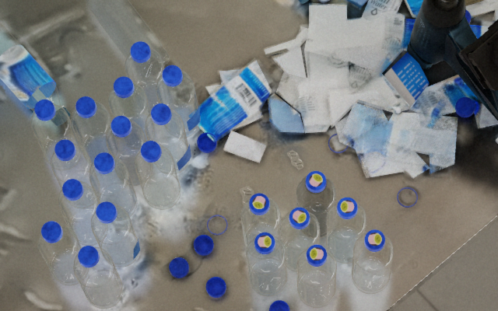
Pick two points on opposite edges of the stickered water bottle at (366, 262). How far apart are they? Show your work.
True size: about 5.5 cm
Edge pixels: (352, 261), (392, 264)
Size in pixels = sqrt((392 - 352)^2 + (264 - 261)^2) = 40 px
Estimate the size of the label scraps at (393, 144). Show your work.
True size: about 17.5 cm
Edge pixels: (338, 137), (455, 153)
Size in pixels = sqrt((455 - 338)^2 + (153 - 137)^2) = 118 px
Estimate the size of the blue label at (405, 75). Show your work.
True size: about 6.0 cm
Edge pixels: (394, 64), (422, 92)
Size in pixels = sqrt((422 - 394)^2 + (92 - 64)^2) = 40 px
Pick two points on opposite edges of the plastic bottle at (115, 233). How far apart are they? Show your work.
True size: about 5.4 cm
Edge pixels: (97, 241), (132, 227)
Size in pixels = sqrt((132 - 97)^2 + (241 - 227)^2) = 38 px
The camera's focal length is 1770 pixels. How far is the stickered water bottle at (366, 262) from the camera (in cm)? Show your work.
Distance from the camera = focal length * true size / size in pixels = 1770 * 5.5 / 40 = 243.4 cm
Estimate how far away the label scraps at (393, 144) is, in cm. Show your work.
Distance from the camera = focal length * true size / size in pixels = 1770 * 17.5 / 118 = 262.5 cm
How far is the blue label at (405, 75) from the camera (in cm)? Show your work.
Distance from the camera = focal length * true size / size in pixels = 1770 * 6.0 / 40 = 265.5 cm
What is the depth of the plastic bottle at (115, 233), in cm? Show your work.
Distance from the camera = focal length * true size / size in pixels = 1770 * 5.4 / 38 = 251.5 cm
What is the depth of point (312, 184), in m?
2.428
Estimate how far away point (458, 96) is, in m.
2.669
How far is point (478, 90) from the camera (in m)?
2.617
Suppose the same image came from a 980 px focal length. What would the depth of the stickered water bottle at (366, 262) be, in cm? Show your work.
Distance from the camera = focal length * true size / size in pixels = 980 * 5.5 / 40 = 134.8 cm
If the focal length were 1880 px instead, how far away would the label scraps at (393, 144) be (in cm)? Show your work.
Distance from the camera = focal length * true size / size in pixels = 1880 * 17.5 / 118 = 278.8 cm
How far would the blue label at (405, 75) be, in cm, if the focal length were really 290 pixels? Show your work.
Distance from the camera = focal length * true size / size in pixels = 290 * 6.0 / 40 = 43.5 cm
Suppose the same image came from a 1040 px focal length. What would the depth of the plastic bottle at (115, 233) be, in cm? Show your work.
Distance from the camera = focal length * true size / size in pixels = 1040 * 5.4 / 38 = 147.8 cm
